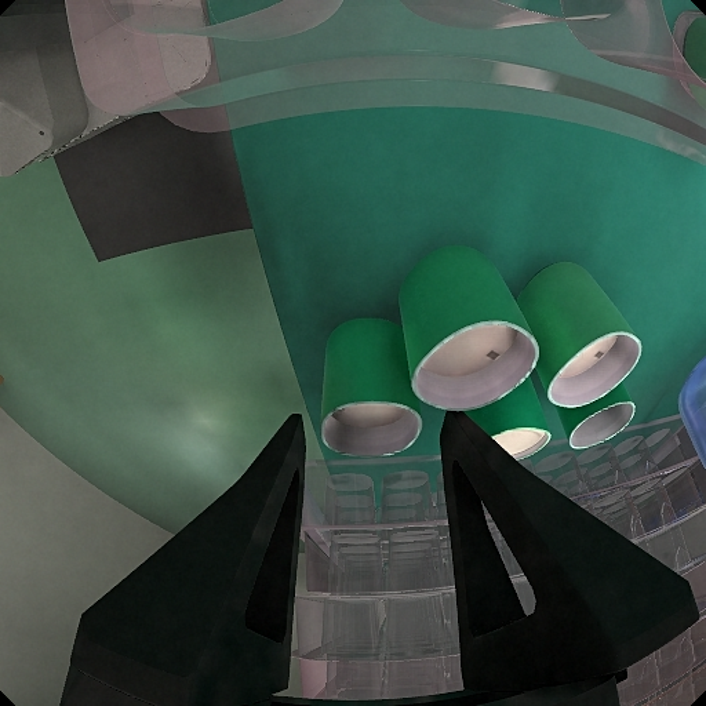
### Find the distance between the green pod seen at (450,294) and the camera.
Roughly 7.1 centimeters from the viewpoint.

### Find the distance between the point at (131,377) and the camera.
Roughly 132.3 centimeters from the viewpoint.

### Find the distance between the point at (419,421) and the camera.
Roughly 8.7 centimeters from the viewpoint.

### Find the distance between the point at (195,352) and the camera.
Roughly 120.3 centimeters from the viewpoint.

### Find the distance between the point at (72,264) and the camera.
Roughly 87.6 centimeters from the viewpoint.

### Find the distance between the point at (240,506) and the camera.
Roughly 5.3 centimeters from the viewpoint.

